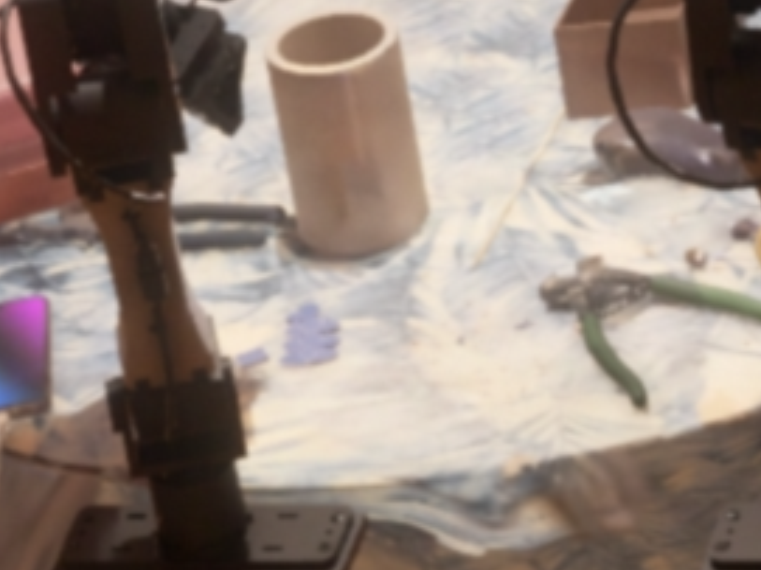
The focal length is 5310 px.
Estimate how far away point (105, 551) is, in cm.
367.1
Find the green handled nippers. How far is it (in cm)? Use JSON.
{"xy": [574, 287], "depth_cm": 388.1}
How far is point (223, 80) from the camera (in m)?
3.748
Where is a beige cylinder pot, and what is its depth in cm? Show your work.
Pixel: (335, 203)
Edges: (325, 8), (369, 252)
Size in the image = sqrt((369 - 325)**2 + (252 - 8)**2) = 248 px
Actual size ~ 18.6 cm
Distance from the camera = focal length * actual size / size in the image = 5310 * 18.6 / 248 = 398.3 cm
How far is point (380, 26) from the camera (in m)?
3.978
